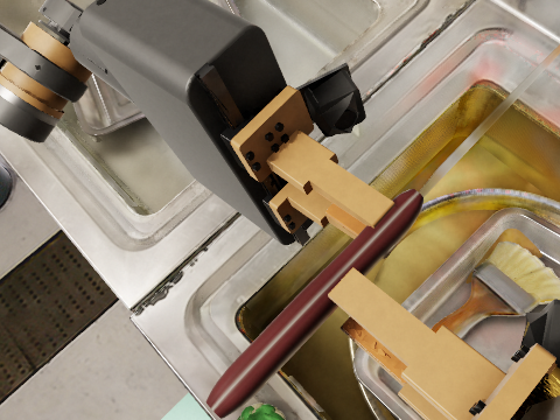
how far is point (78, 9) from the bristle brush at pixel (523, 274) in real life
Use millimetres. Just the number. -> 541
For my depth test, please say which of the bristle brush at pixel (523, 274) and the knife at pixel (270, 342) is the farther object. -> bristle brush
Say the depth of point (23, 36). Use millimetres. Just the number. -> 369
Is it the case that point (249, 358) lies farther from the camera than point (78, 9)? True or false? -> false
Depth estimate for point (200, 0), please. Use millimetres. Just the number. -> 231
